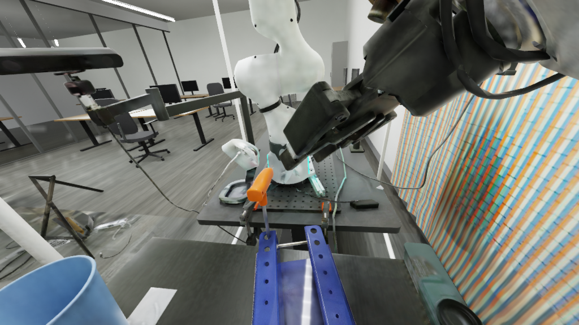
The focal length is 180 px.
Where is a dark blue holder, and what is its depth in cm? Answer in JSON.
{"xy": [318, 284], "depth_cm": 20.2}
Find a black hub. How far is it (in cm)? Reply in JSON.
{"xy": [370, 205], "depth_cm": 52.5}
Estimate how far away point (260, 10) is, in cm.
40.8
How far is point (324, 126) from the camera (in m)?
0.12
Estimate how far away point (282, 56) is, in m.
0.46
